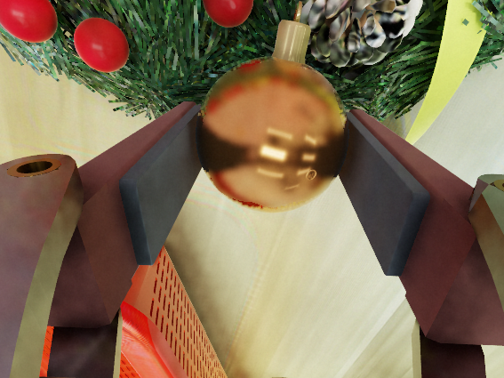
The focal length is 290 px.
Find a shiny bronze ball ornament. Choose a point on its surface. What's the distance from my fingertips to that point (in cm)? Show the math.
Where the fingertips would meet: pixel (271, 133), depth ≈ 10.7 cm
Shiny bronze ball ornament: pixel (272, 148), depth ≈ 7.3 cm
Forward = object depth − fingertip depth = 7.3 − 10.7 = -3.4 cm
Right of the fingertips ≈ -0.1 cm
Down from the fingertips ≈ 1.1 cm
Total distance = √(forward² + right² + down²) = √((-3.4)² + (-0.1)² + 1.1²) = 3.6 cm
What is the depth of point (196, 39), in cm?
9.8
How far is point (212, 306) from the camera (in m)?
0.269
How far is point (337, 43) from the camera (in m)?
0.101
